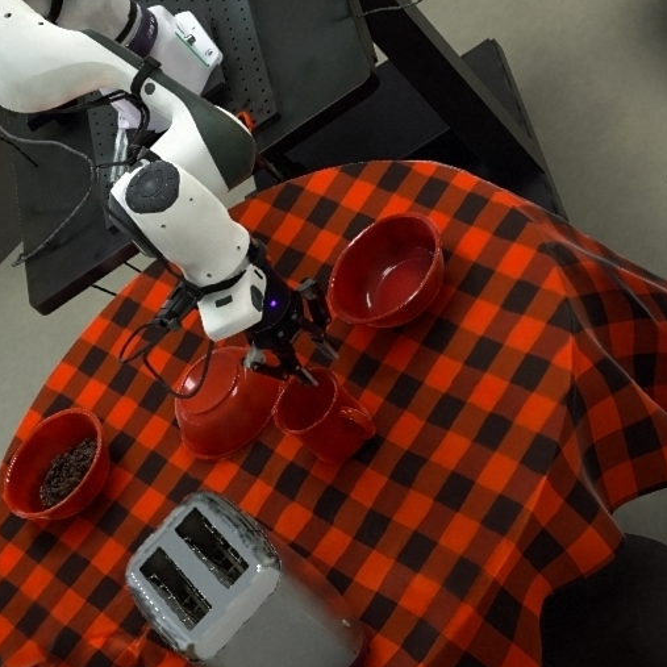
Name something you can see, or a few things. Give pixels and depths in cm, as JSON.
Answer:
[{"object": "silver toaster", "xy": [265, 597], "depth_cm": 236.4}, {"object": "red bowl", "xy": [396, 280], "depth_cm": 277.9}, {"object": "red mug", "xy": [320, 424], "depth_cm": 261.2}]

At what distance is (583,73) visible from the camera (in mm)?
3986

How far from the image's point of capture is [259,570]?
236.4 centimetres

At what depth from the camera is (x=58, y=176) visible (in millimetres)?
3366

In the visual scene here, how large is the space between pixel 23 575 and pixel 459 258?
0.703 meters

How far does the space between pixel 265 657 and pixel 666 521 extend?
3.562 ft

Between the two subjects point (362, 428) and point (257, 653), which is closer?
point (257, 653)

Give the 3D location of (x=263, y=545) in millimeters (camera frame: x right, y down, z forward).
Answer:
(-74, 226, 2397)

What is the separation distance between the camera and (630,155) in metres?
3.796

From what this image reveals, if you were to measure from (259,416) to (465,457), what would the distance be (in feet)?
1.086

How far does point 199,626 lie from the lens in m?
2.369

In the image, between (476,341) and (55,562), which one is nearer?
(476,341)

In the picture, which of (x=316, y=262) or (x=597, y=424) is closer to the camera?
(x=597, y=424)

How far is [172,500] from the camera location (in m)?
2.806

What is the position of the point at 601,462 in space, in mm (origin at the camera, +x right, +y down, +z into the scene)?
(307, 147, 2571)

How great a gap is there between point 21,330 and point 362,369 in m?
1.944

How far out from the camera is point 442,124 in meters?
3.778

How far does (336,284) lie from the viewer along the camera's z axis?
2.772 meters
